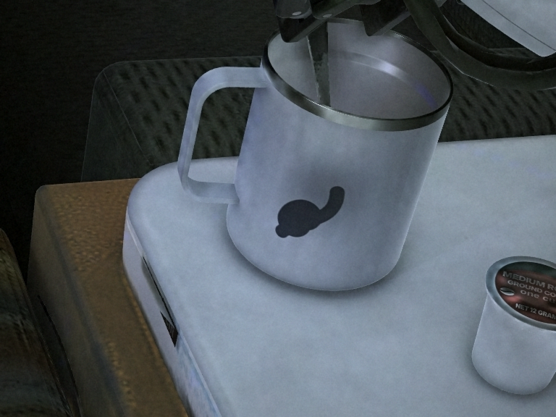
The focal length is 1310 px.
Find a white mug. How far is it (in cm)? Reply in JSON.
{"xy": [362, 184], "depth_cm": 57.1}
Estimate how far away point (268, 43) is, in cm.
58.5
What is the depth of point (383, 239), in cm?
59.9
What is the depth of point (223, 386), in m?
0.55
